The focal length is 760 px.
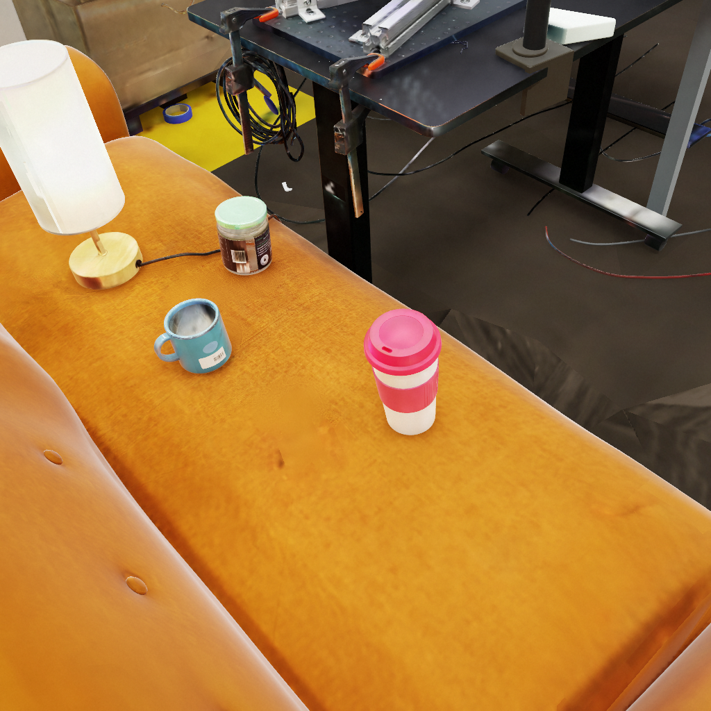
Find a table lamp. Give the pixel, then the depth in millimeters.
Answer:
(98, 266), 1312 millimeters

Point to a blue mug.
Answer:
(190, 342)

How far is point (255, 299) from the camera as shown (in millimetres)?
1260

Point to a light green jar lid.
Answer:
(240, 214)

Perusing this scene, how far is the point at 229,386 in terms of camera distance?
113.5cm

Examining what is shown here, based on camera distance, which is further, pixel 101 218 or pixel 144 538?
pixel 101 218

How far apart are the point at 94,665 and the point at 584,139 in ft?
5.804

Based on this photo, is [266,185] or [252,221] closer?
[252,221]

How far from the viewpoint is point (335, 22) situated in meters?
1.238

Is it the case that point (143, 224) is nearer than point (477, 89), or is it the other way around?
point (477, 89)

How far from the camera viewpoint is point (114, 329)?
1245 mm

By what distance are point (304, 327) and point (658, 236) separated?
3.692 feet

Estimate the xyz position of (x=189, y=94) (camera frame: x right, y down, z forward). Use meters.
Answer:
(-0.586, -0.920, 2.693)

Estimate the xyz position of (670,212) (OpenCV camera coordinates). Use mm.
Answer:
(860, -391, 2085)

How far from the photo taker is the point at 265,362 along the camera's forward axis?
3.810ft

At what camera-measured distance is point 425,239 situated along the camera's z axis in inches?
80.95

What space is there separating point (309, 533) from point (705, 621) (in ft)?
1.561

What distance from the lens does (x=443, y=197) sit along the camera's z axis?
7.174ft

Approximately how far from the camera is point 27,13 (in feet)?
7.796

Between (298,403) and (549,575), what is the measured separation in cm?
42.0
